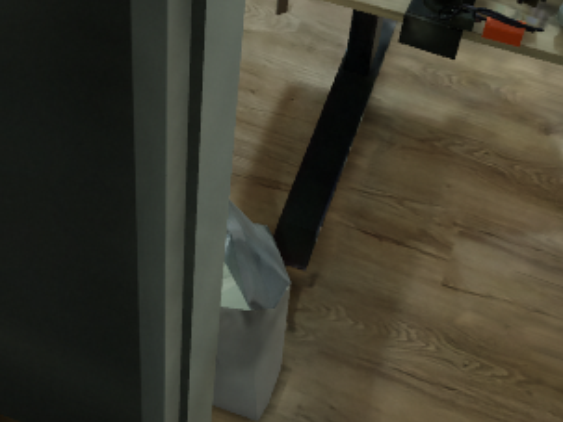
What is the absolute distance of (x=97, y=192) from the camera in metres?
1.591

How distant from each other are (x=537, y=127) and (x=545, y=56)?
97.7 centimetres

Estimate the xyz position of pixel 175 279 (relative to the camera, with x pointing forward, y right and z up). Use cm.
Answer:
(164.2, -13.3, -8.7)

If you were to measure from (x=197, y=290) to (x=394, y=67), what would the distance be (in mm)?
1216

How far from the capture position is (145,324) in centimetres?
169.5

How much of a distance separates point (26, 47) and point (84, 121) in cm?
12.1

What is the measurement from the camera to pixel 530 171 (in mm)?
2714

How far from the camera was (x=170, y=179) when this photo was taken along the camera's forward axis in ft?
4.634

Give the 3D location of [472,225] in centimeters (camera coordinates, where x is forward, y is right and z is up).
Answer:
(263.3, 37.7, -2.9)

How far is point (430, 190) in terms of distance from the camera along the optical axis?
267.0cm

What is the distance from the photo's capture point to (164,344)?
1.726 meters

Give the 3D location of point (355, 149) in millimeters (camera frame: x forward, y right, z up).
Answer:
(2711, 152, 127)

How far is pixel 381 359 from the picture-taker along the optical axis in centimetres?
246.0

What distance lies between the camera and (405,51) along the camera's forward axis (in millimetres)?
2861

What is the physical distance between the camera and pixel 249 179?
265.1 centimetres
